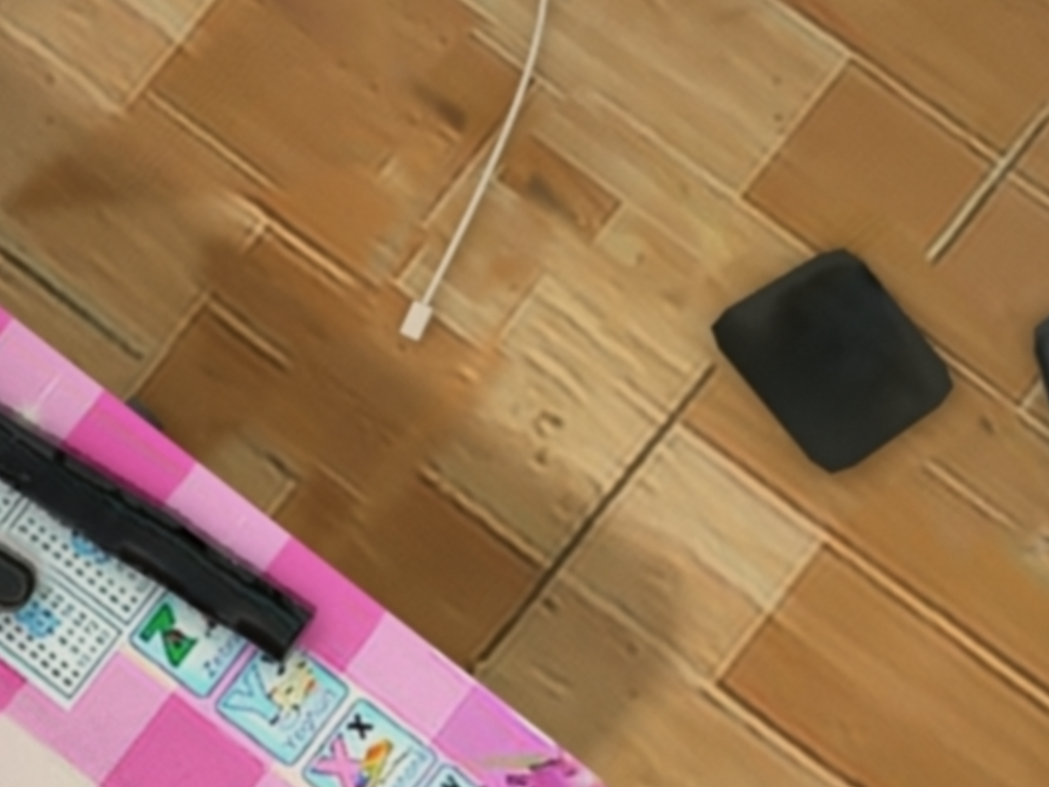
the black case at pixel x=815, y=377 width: 0.08 metres
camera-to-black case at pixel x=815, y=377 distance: 1.23 metres
